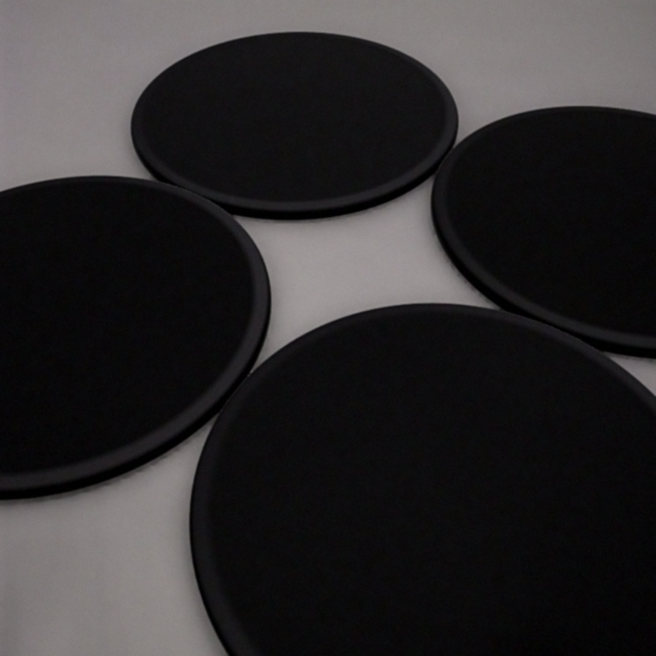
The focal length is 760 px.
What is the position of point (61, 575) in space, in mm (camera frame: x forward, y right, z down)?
(154, -54, 50)

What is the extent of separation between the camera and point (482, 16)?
318mm

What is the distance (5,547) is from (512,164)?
0.179 meters

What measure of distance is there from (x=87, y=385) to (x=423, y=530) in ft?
0.280

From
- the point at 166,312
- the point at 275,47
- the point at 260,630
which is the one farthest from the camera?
the point at 275,47

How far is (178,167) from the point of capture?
0.239 metres

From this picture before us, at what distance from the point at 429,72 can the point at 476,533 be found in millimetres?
184

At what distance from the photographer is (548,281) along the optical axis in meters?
0.204

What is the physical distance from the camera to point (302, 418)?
0.174 m

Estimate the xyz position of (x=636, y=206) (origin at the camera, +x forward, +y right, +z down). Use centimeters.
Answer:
(22.5, 9.2, -3.6)

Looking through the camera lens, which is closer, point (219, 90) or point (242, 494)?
point (242, 494)

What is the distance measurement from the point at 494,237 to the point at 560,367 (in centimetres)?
4.9

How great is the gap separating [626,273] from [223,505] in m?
0.124

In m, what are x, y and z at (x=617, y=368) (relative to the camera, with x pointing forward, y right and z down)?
(0.183, 0.070, 0.010)

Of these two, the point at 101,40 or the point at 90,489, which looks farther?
the point at 101,40

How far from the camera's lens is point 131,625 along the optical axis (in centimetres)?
14.7

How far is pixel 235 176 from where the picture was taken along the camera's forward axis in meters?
0.236

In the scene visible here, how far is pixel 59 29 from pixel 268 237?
0.525 feet

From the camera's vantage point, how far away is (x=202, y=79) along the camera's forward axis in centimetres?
27.6

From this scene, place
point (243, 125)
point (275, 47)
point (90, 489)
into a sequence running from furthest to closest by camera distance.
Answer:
point (275, 47), point (243, 125), point (90, 489)

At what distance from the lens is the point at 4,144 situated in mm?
256

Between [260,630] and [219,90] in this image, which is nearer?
[260,630]

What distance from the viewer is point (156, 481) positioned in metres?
0.168
